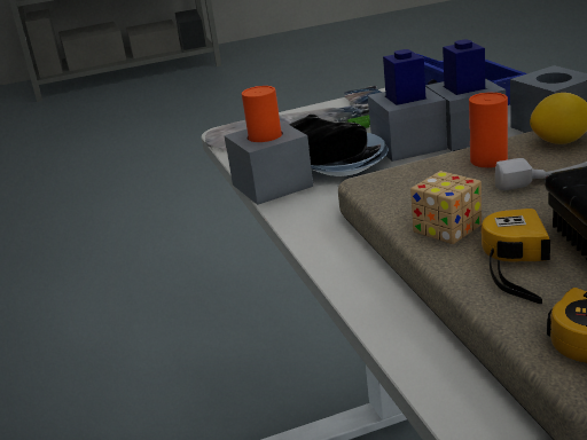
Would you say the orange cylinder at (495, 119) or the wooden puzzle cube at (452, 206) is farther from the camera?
The orange cylinder
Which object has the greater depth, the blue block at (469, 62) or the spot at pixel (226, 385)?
The spot at pixel (226, 385)
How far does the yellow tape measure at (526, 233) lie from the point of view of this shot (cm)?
82.2 cm
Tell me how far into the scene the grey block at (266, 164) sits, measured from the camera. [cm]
113.1 cm
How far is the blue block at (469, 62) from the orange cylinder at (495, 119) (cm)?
21.5 cm
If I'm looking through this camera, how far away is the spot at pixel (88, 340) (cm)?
220.3 cm
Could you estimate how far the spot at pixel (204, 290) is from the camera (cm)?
236.9 cm
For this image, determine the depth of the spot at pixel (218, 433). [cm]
180.3 cm
